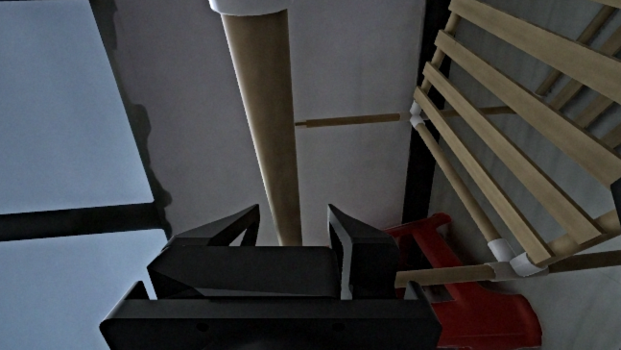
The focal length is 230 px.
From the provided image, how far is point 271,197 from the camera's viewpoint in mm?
115

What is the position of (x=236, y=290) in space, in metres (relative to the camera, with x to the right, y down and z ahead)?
(-0.025, 0.038, 0.076)

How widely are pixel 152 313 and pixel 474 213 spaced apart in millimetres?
398

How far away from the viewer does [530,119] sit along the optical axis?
0.245 metres

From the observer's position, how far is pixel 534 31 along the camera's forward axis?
231mm

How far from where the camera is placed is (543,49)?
0.738ft

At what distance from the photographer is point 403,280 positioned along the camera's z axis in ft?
0.917

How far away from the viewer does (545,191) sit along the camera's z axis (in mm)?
237

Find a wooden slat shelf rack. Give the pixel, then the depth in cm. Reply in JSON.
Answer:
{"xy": [255, 31], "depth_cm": 5.5}

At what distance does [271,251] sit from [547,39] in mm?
326

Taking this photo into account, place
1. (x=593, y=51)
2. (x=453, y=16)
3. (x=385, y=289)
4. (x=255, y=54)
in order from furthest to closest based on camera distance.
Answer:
1. (x=453, y=16)
2. (x=593, y=51)
3. (x=385, y=289)
4. (x=255, y=54)

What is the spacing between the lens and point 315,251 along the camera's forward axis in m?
0.089

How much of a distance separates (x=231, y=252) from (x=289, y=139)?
0.161 feet

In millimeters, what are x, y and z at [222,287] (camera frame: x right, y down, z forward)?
(-31, 38, 79)

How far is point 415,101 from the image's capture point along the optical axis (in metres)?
0.470

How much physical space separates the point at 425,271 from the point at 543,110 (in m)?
0.215

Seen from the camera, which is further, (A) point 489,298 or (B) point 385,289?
(A) point 489,298

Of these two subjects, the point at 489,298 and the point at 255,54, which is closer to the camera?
the point at 255,54
